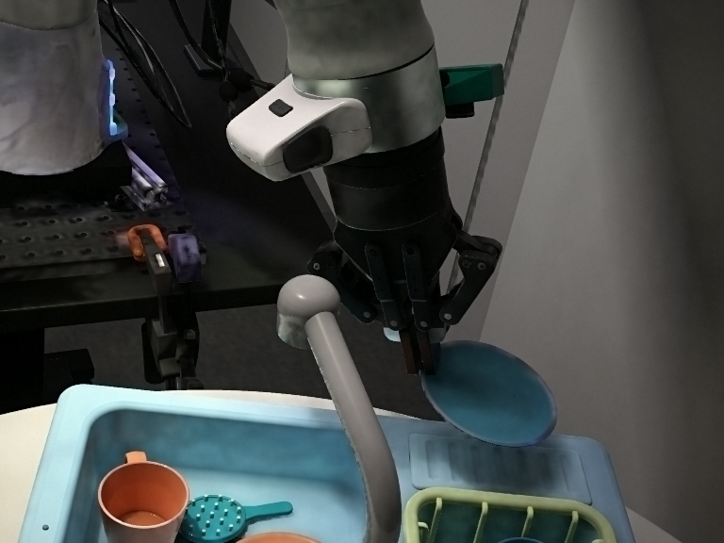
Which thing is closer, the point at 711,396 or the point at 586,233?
the point at 711,396

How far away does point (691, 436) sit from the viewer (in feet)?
5.448

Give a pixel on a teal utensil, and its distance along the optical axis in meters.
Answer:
(197, 519), 0.818 meters

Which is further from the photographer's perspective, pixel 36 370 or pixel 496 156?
pixel 496 156

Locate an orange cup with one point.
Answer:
[151, 493]

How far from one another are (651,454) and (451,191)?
0.904 metres

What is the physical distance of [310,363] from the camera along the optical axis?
270.8cm

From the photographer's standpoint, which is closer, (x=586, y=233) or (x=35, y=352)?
(x=35, y=352)

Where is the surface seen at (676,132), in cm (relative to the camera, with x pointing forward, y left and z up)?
(169.9, -44.6, 19.7)

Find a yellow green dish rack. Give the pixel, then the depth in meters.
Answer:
(577, 507), 0.803 meters

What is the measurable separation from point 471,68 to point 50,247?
49.7 centimetres

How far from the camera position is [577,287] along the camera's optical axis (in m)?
2.005

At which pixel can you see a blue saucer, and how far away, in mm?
(479,400), 818 mm

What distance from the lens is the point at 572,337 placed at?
2.022 meters

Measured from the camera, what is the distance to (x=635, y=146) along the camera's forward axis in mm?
1812

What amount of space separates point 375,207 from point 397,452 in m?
0.195

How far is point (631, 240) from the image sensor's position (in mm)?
1826

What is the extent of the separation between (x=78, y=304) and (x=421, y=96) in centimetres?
49.1

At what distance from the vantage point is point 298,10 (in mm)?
663

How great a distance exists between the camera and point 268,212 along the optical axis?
1.237m

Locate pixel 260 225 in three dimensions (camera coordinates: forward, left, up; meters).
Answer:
(1.215, 0.103, 0.046)
